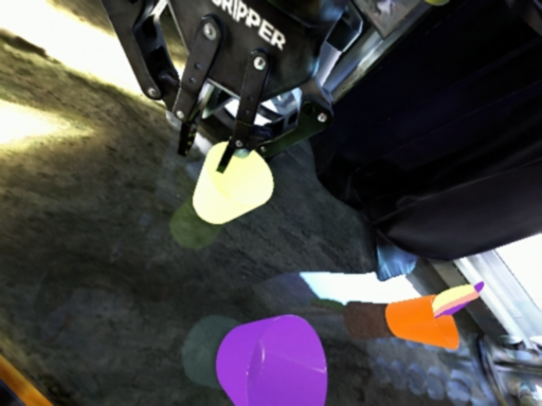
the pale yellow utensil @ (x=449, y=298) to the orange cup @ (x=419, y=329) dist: 2.9 inches
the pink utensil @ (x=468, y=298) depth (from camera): 10.5 inches
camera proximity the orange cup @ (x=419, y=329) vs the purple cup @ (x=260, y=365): The purple cup
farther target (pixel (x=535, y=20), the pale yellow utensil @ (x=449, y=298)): The pale yellow utensil @ (x=449, y=298)
